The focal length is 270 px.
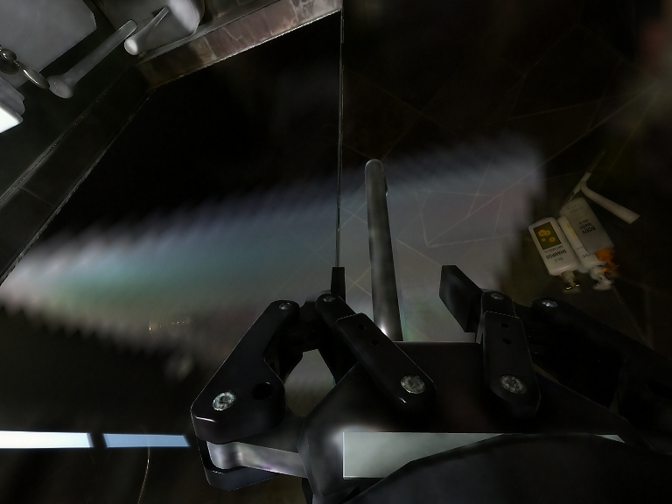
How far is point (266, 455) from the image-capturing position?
69 millimetres

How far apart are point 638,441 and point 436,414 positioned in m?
0.04

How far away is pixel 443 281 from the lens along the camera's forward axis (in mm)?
161

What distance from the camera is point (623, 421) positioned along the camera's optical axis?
66 mm

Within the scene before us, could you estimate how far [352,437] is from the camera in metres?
0.06

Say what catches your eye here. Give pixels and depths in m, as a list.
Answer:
- toilet flush lever (31,75): 0.501 m

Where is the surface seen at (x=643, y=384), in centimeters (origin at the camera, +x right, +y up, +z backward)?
(8.2, -3.5, -7.3)

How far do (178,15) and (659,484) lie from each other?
4.126 feet

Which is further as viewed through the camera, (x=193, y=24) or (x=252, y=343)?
(x=193, y=24)

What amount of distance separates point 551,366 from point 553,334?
0.01 m

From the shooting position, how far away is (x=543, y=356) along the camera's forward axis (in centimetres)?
11.6

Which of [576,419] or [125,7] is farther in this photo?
[125,7]

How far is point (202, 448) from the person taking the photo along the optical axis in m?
0.07

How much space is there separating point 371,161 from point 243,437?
252 millimetres

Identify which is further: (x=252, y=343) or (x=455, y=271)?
(x=455, y=271)

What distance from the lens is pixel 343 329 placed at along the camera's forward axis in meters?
0.09

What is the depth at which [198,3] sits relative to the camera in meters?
0.90

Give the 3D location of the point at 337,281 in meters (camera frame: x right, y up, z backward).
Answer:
(0.001, -0.015, -0.144)
